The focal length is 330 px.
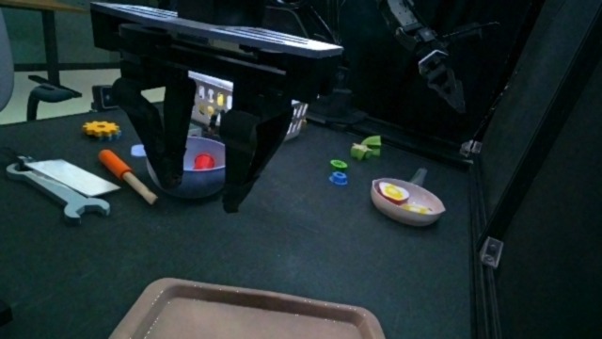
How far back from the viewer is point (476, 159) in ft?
2.892

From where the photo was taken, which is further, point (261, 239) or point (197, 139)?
point (197, 139)

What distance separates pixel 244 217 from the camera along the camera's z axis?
0.446 metres

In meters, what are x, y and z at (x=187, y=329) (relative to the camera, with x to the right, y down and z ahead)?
(-0.094, 0.133, 0.277)

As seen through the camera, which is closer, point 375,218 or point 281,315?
point 281,315

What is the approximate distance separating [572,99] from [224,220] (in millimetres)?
426

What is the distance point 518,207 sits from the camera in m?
0.430

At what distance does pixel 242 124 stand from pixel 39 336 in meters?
0.235

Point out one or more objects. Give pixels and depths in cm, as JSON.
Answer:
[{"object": "white toy cleaver", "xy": [72, 173], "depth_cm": 43.9}, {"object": "grey blue wrench", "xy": [59, 195], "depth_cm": 39.1}, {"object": "frying pan", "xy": [397, 215], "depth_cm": 50.4}, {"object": "orange toy screwdriver", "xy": [108, 158], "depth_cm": 47.8}]

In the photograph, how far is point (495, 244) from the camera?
437 mm

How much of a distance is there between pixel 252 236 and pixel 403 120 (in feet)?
2.562

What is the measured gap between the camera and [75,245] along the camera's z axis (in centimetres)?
33.9

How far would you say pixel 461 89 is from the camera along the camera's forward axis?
0.745 meters

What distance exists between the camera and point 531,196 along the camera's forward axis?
39.9 cm

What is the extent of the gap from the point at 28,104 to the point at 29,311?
959 millimetres

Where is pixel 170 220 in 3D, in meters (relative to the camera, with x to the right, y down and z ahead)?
(-0.160, 0.063, 0.408)

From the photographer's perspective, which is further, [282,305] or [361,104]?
[361,104]

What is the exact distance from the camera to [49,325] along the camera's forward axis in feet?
0.849
